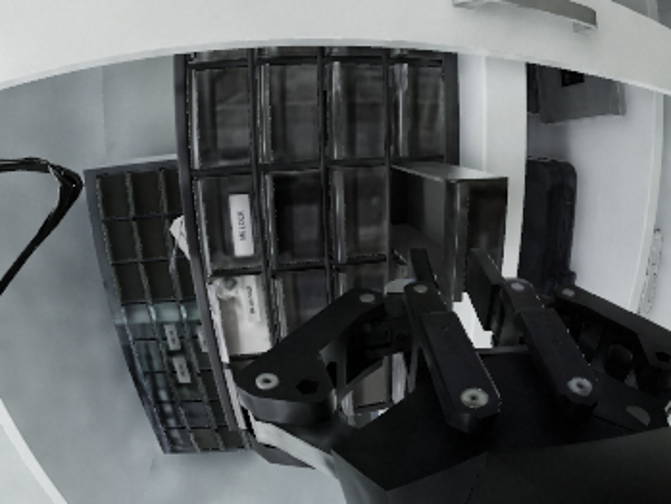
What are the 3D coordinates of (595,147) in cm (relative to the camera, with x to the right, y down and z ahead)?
(32.6, -12.7, 38.2)

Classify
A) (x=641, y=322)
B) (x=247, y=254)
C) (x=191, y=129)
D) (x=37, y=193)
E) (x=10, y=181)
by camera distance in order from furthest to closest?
(x=37, y=193) → (x=10, y=181) → (x=247, y=254) → (x=191, y=129) → (x=641, y=322)

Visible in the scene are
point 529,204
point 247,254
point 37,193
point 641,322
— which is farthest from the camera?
point 529,204

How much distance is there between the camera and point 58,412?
0.336 meters

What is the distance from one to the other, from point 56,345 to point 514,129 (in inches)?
20.66

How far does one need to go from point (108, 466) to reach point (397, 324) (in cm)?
54.3

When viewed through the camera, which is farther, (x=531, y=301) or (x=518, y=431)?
(x=531, y=301)

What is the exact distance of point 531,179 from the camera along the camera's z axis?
1.443 ft

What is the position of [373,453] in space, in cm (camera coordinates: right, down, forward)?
(0.7, 4.0, 6.8)

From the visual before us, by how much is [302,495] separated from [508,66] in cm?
64.3

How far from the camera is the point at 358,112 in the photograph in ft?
0.793

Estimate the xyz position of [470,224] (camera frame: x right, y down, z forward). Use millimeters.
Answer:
(72, -14, 192)

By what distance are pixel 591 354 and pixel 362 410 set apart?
246mm

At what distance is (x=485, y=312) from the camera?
0.449 ft

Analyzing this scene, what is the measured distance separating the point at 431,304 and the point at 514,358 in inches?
1.24

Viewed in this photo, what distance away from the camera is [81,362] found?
42.1 centimetres

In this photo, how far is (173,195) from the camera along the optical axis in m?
0.443

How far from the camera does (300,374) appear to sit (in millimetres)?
88

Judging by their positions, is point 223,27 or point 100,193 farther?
point 100,193

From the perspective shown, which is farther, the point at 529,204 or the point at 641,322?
the point at 529,204

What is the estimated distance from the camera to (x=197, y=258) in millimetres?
253

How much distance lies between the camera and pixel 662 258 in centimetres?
45.0

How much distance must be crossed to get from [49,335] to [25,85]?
0.288 metres
